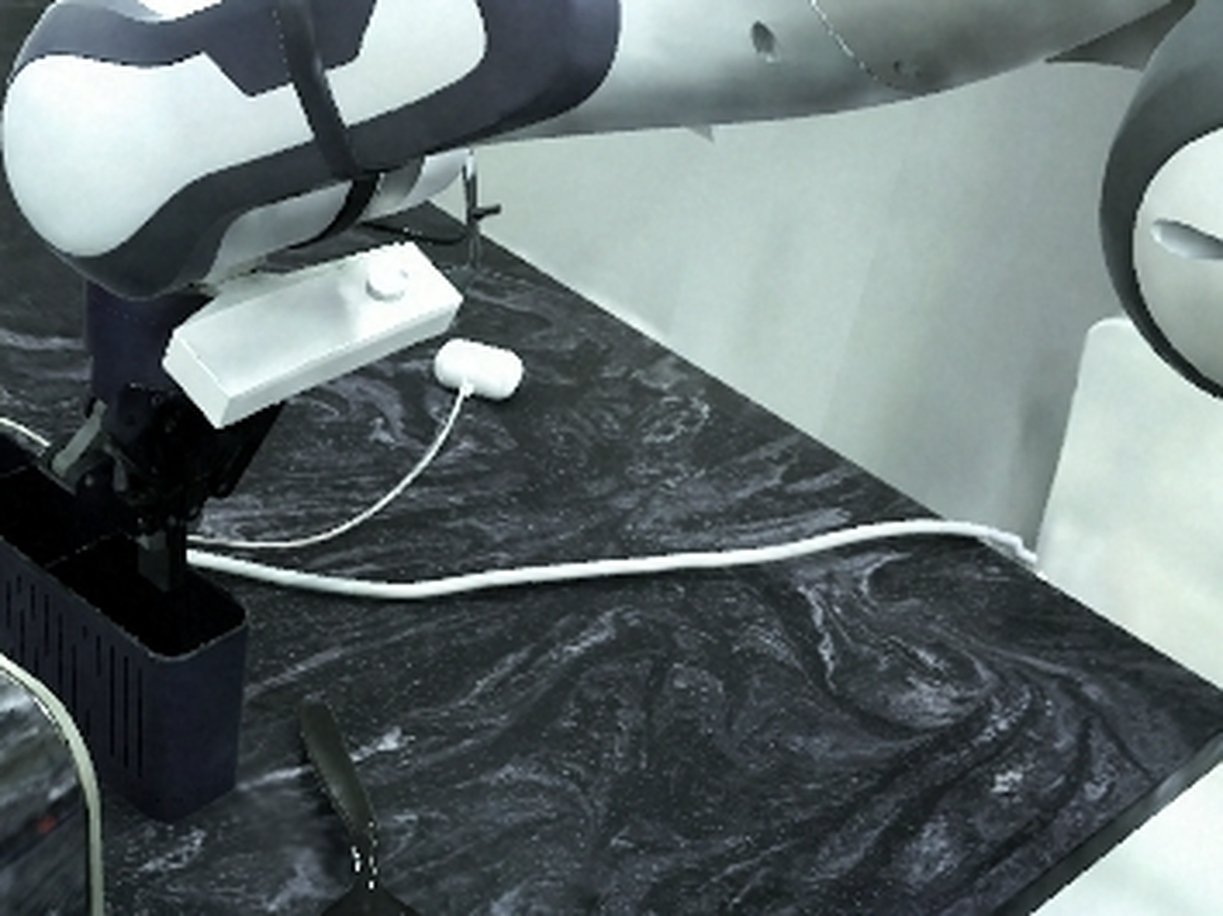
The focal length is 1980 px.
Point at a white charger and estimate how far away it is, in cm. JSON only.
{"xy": [499, 364], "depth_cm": 134.9}
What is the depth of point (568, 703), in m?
1.113
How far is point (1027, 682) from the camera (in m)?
1.195
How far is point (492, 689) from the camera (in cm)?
111.2
